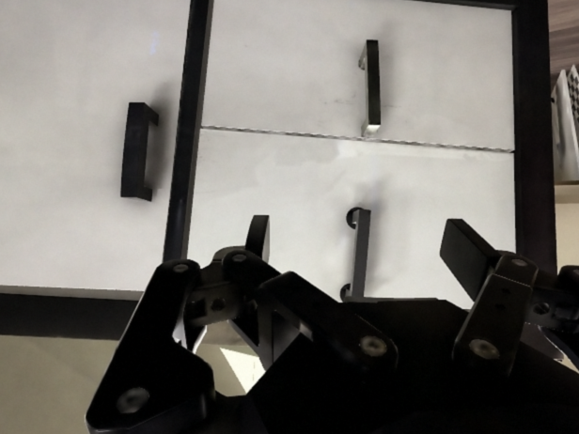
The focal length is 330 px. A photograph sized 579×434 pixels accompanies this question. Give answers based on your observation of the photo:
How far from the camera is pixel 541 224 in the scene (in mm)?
324

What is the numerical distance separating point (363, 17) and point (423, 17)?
6.7 cm

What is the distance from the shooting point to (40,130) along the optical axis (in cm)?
33.3

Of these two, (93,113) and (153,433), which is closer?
(153,433)

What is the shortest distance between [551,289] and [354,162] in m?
0.239

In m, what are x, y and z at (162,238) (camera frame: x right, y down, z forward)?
(-0.119, 0.020, 0.320)

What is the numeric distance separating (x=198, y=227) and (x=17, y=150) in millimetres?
188

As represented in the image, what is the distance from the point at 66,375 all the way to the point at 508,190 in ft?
3.621

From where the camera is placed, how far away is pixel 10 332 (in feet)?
1.006

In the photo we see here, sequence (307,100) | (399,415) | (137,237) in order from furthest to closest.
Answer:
(307,100)
(137,237)
(399,415)

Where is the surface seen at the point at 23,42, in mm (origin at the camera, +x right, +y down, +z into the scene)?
(-265, -175, 344)

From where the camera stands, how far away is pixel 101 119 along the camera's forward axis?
33.4cm

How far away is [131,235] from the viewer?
320 millimetres

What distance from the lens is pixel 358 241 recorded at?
0.294 metres

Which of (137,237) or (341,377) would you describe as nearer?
(341,377)

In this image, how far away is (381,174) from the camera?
0.332m

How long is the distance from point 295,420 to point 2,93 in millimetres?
423

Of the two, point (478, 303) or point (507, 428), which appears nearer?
point (507, 428)

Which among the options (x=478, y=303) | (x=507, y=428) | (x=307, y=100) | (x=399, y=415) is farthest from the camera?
(x=307, y=100)

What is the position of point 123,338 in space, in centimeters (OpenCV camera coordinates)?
(-3.9, 2.9, 8.2)

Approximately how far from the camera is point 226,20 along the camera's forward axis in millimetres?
350

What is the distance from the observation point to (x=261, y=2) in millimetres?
353

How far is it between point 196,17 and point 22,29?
17.4cm
